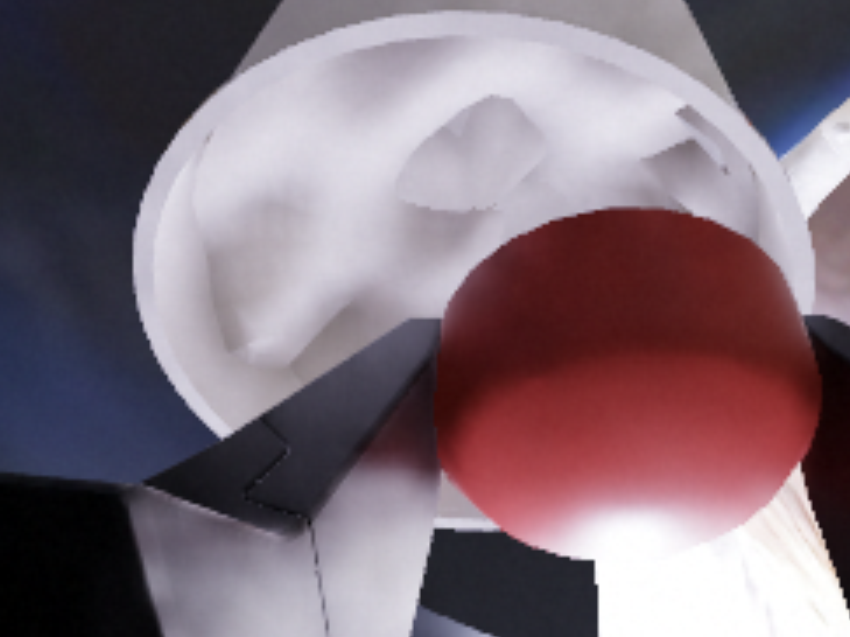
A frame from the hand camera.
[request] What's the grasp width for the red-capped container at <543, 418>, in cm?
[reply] Around 3.9 cm, I'd say.
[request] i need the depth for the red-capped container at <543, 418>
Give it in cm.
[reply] About 9.0 cm from the camera.
